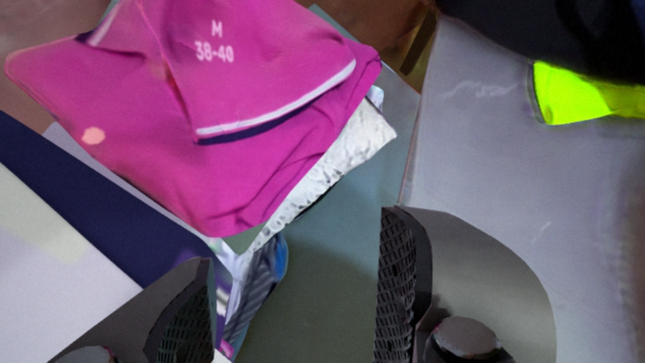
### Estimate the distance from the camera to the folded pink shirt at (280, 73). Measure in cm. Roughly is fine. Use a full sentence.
Seen from the camera, the folded pink shirt at (280, 73) lies at a depth of 25 centimetres.

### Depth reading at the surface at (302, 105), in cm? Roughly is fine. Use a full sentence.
The estimated depth of the surface at (302, 105) from the camera is 25 centimetres.

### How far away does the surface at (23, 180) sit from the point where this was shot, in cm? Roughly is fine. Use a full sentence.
The surface at (23, 180) is at a depth of 27 centimetres.

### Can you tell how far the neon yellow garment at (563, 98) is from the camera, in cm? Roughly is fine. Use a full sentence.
From the viewpoint of this photo, the neon yellow garment at (563, 98) is 38 centimetres away.

